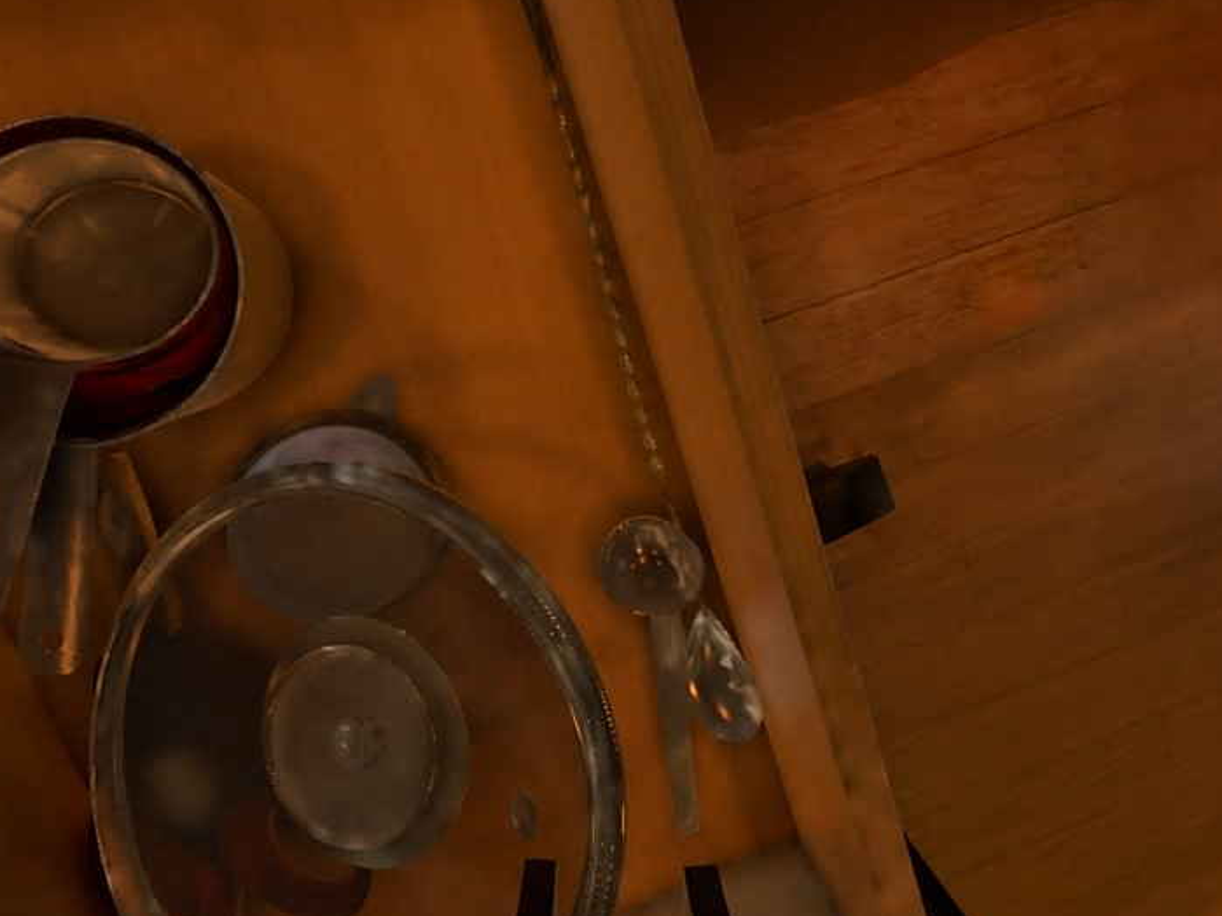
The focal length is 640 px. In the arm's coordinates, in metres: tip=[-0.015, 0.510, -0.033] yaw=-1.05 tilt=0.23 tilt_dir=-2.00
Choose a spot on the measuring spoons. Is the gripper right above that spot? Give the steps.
Measuring spoons: pixel (635, 555)
Going straight down, the gripper lands at: (607, 837)
Gap right in the picture ≈ 0.025 m
Gap up in the picture ≈ 0.032 m
Picture right, in the arm's axes = (cos(yaw), sin(yaw)) = (cos(-1.05), sin(-1.05)) = (0.498, -0.867)
Picture up, in the arm's axes = (-sin(yaw), cos(yaw)) = (0.867, 0.498)
Move = gap right × picture right + gap up × picture up = 0.025 × (0.498, -0.867) + 0.032 × (0.867, 0.498) = (0.040, -0.006) m
Goal = tip + move = (-0.015, 0.510) + (0.040, -0.006) = (0.025, 0.504) m
Length of the move = √(0.040² + (-0.006)²) = 0.040 m
Lined up (within 0.02 m)? 0.040 ≥ 0.02, so no
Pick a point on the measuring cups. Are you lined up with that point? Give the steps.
Measuring cups: pixel (35, 345)
Going straight down, the gripper lands at: (607, 837)
Gap right in the picture ≈ -0.144 m
Gap up in the picture ≈ 0.118 m
Picture right, in the arm's axes = (cos(yaw), sin(yaw)) = (cos(-1.05), sin(-1.05)) = (0.498, -0.867)
Picture up, in the arm's axes = (-sin(yaw), cos(yaw)) = (0.867, 0.498)
Move = gap right × picture right + gap up × picture up = -0.144 × (0.498, -0.867) + 0.118 × (0.867, 0.498) = (0.031, 0.184) m
Goal = tip + move = (-0.015, 0.510) + (0.031, 0.184) = (0.016, 0.694) m
Length of the move = √(0.031² + 0.184²) = 0.187 m
Lined up (within 0.02 m)? 0.187 ≥ 0.02, so no
